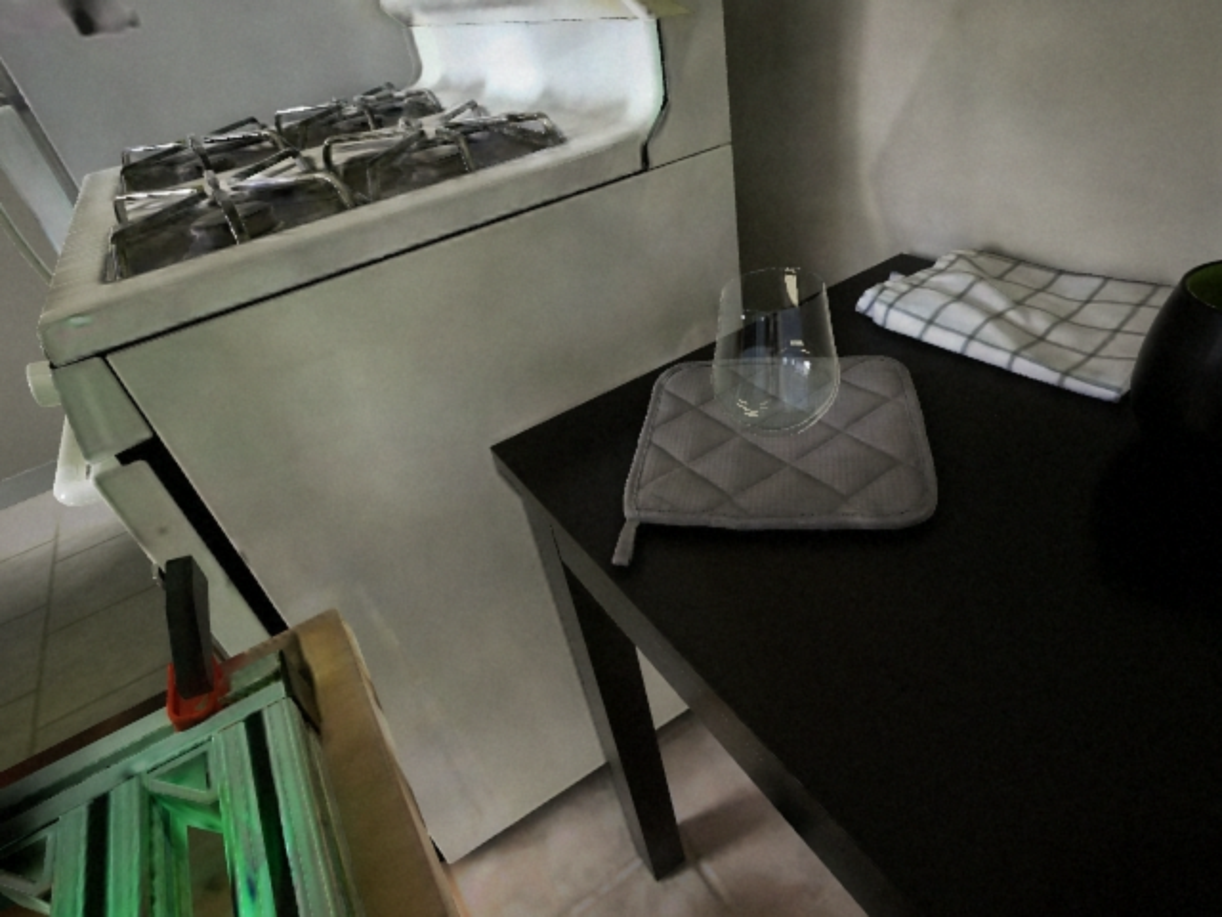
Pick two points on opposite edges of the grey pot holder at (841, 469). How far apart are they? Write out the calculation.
Real size ≈ 21.1 cm
Edge pixels: (632, 467), (925, 428)
Size in pixels = √((925 - 632)² + (467 - 428)²) = 296 px
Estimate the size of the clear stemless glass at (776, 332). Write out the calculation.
Real size ≈ 12.1 cm
Edge pixels: (776, 267), (776, 437)
Size in pixels = 437 - 267 = 170 px
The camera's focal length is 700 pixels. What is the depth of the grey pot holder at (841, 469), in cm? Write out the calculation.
Depth = focal length × real size / size in pixels = 700 × 21.1 / 296 = 49.9 cm
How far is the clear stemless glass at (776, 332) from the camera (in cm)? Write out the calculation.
Depth = focal length × real size / size in pixels = 700 × 12.1 / 170 = 49.8 cm
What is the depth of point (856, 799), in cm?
31.5
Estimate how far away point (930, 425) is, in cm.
51.8
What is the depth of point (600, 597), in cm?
54.5
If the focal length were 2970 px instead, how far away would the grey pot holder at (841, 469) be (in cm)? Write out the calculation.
Depth = focal length × real size / size in pixels = 2970 × 21.1 / 296 = 211.7 cm
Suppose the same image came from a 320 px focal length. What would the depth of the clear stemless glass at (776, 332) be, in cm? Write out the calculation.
Depth = focal length × real size / size in pixels = 320 × 12.1 / 170 = 22.8 cm
